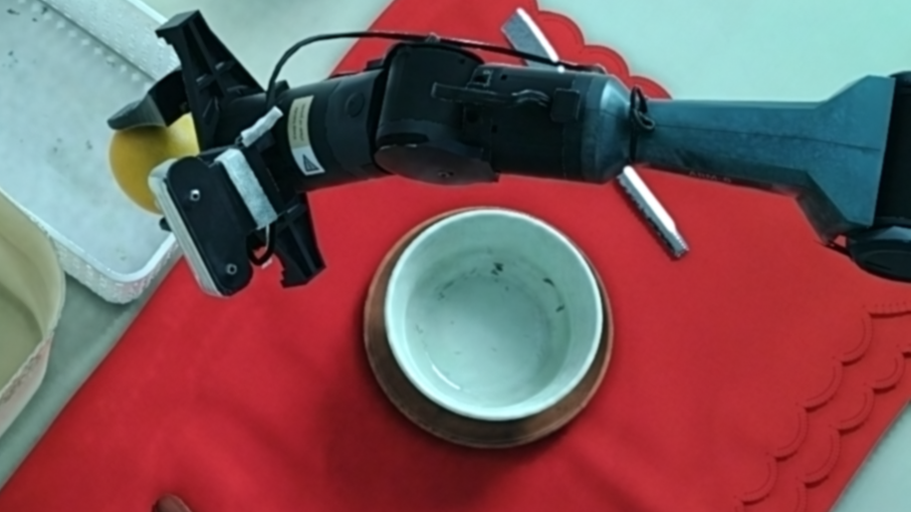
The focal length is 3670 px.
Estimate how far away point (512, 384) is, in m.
2.190
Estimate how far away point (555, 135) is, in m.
1.866
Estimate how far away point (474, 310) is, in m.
2.202
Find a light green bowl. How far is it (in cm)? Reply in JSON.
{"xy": [531, 309], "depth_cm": 220.4}
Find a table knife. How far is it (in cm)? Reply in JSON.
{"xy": [637, 195], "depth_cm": 223.5}
